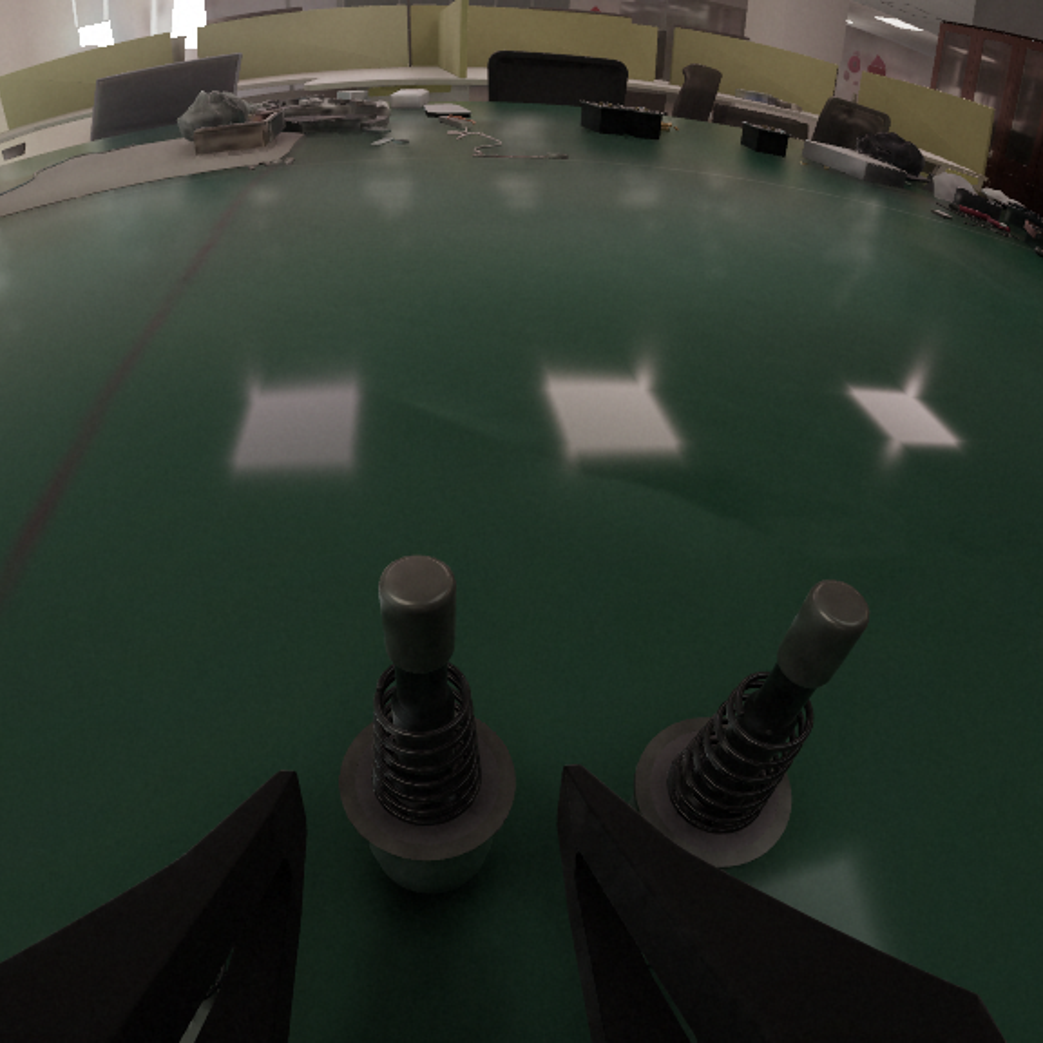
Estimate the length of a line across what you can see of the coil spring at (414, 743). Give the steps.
Physical size: about 1.6 cm
Edges: (373, 743), (478, 743)
Size in pixels = 478 - 373 = 105 px
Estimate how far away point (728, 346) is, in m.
0.311
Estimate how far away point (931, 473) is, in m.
0.235
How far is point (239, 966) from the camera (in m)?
0.075
